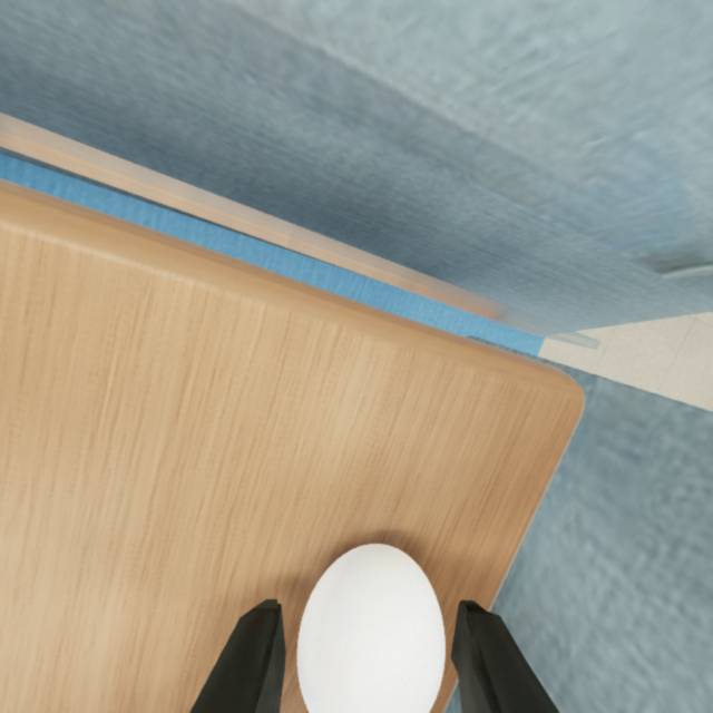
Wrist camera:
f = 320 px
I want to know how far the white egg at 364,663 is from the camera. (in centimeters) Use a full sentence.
Along the camera's viewing axis, the white egg at 364,663 is 7.7 cm out.
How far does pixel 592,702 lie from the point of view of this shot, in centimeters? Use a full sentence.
Pixel 592,702 appears at a camera distance of 10.8 cm.
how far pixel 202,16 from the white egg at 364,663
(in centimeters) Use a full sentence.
The estimated distance from the white egg at 364,663 to pixel 202,16 is 18.5 cm.
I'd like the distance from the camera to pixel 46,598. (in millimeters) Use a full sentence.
Pixel 46,598 has a depth from the camera of 91 mm.
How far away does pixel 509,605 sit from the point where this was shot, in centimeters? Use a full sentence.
The distance between the lens and pixel 509,605 is 14.4 cm.
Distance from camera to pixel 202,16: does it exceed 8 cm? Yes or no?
Yes.
